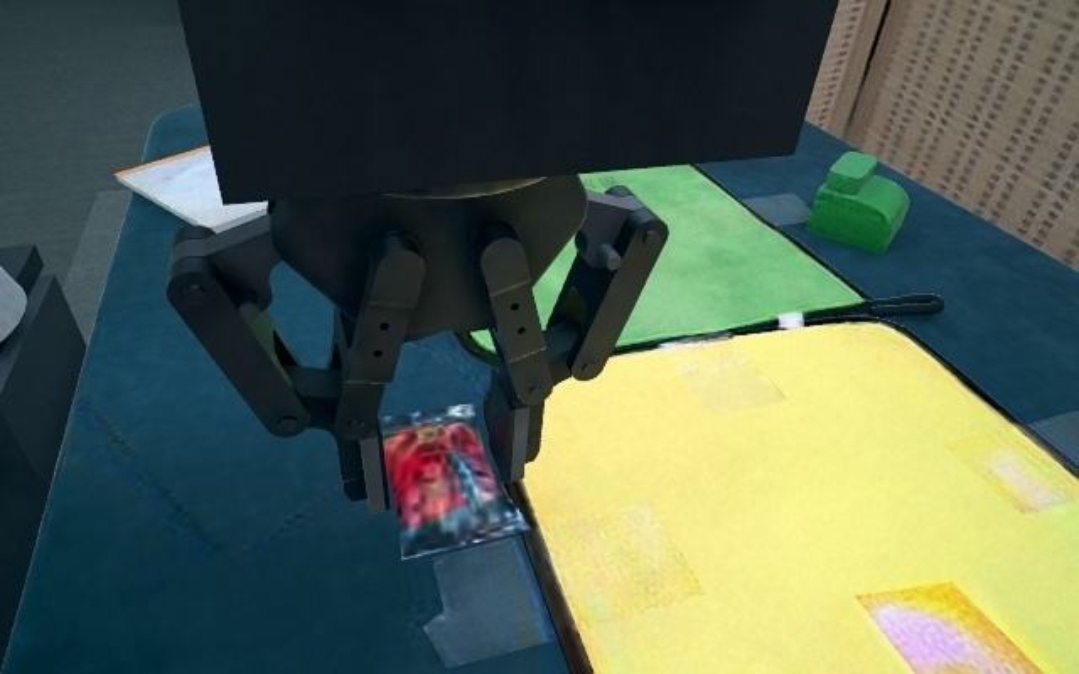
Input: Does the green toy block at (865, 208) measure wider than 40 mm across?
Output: yes
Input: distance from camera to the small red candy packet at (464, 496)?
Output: 233 mm
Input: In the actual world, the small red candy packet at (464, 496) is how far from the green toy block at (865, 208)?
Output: 447 mm
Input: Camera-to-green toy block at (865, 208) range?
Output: 543 mm
